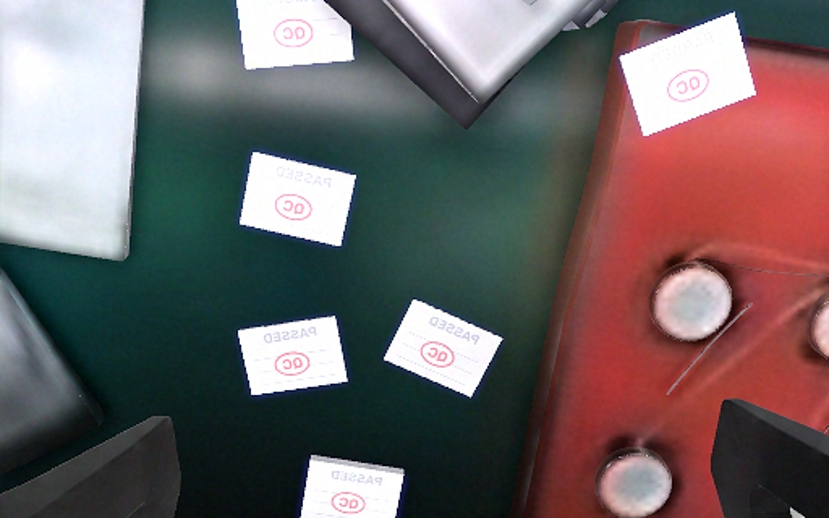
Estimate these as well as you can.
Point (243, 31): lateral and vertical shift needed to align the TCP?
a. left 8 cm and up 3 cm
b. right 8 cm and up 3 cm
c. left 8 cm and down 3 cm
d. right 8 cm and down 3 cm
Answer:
a
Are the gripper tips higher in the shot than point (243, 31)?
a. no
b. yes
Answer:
a
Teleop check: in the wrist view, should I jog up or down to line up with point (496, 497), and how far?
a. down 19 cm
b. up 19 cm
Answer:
a
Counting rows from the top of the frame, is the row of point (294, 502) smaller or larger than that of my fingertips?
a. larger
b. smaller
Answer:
a
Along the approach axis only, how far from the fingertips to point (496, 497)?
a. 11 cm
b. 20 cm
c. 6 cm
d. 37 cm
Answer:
b
